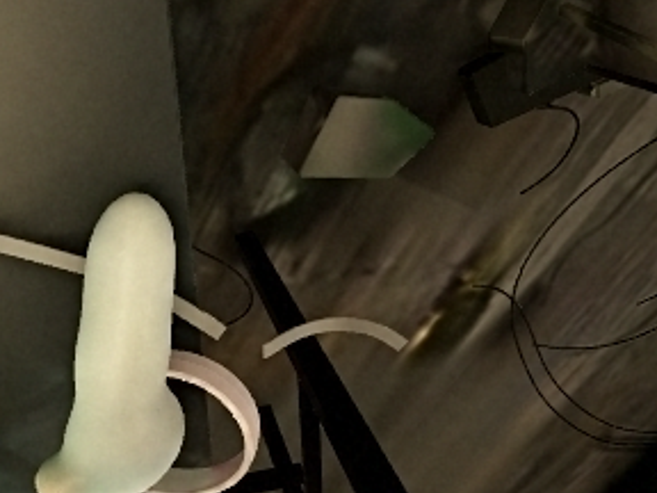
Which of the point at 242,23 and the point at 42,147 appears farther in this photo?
the point at 242,23

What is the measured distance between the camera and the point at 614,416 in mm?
1658

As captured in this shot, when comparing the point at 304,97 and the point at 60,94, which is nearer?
the point at 60,94

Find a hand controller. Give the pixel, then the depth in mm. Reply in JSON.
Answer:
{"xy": [117, 418], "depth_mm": 183}

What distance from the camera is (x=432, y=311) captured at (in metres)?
1.27

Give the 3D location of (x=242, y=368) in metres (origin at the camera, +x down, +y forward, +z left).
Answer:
(0.278, 1.164, 0.197)

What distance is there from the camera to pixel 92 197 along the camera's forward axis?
189mm

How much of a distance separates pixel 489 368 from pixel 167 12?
136.7 centimetres

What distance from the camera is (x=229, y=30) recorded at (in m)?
0.87

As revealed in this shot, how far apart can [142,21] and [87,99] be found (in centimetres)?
3.1

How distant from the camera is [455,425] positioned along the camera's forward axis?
58.11 inches

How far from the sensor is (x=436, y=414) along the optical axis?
1434mm

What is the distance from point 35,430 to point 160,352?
3.92 inches

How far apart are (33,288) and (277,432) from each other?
41.00 inches

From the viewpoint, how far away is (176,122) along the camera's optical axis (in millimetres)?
190

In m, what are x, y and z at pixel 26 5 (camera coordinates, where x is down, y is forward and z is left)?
(-0.078, 0.157, 0.096)

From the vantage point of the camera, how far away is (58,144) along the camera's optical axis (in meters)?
0.18
